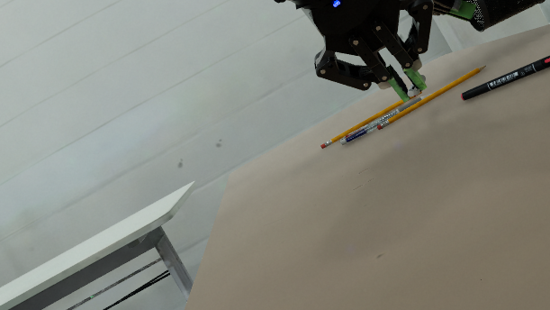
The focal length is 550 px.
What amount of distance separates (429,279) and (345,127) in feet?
2.476

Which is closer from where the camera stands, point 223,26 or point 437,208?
point 437,208

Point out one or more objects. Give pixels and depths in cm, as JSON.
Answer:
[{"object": "multicolour pen", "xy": [370, 128], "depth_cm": 77.6}]

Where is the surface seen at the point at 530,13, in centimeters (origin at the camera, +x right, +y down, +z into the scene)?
(105.1, -57.9, 224.8)

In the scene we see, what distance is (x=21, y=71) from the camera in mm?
2312

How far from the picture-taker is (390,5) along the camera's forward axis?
508 mm

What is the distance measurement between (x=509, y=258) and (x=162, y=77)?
7.292 ft

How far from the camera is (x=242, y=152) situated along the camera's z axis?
238.9 cm

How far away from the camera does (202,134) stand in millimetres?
2373

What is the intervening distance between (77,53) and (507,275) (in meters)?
2.340

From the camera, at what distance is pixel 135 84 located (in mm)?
2342

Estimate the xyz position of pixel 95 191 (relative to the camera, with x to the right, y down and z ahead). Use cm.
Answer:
(-76.4, 15.5, 236.5)

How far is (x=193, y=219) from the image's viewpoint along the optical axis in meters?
2.398

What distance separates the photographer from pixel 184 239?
2402 millimetres

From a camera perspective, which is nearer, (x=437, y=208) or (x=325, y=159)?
(x=437, y=208)

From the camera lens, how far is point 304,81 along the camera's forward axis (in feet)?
7.814

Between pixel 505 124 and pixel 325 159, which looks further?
pixel 325 159

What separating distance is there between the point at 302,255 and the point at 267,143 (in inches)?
78.89
